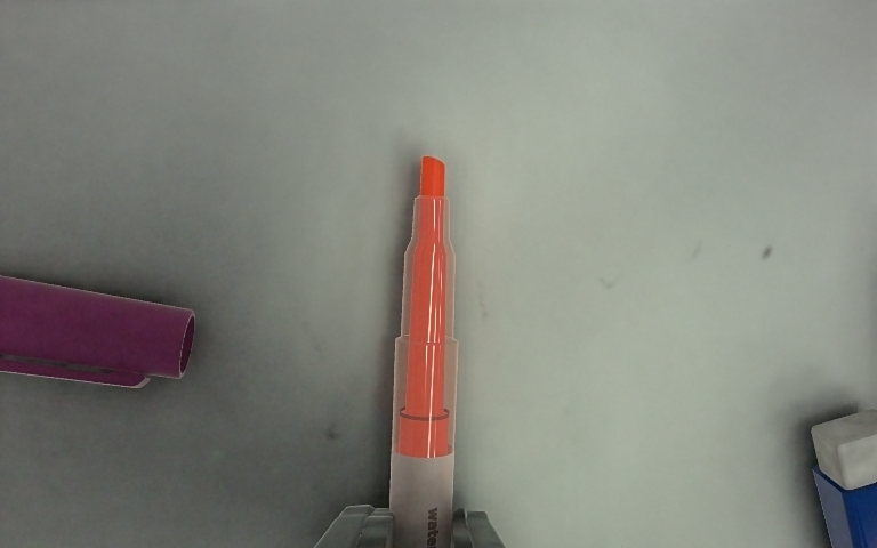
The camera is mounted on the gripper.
Q: how far are the fingertips from the purple pen cap at pixel [62, 315]?
[A] 43 mm
[B] 60 mm
[C] 30 mm
[D] 85 mm
B
